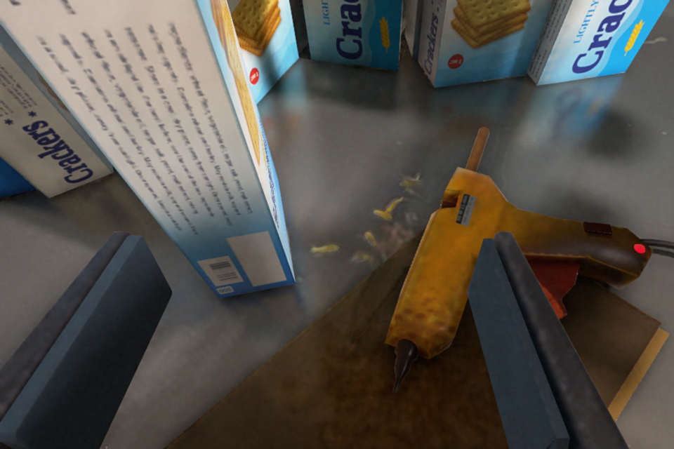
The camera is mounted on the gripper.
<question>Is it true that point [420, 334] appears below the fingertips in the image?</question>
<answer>Yes</answer>
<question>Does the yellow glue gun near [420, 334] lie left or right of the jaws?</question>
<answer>Right</answer>
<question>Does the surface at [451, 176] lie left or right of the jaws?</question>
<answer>Right</answer>
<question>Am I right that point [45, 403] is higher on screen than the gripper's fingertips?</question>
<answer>No</answer>
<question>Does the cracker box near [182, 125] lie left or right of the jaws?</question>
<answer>Left</answer>
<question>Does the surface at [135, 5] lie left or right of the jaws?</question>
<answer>Left</answer>
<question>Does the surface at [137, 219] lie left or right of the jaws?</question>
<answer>Left</answer>
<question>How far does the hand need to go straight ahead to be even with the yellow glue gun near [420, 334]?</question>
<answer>2.4 in</answer>
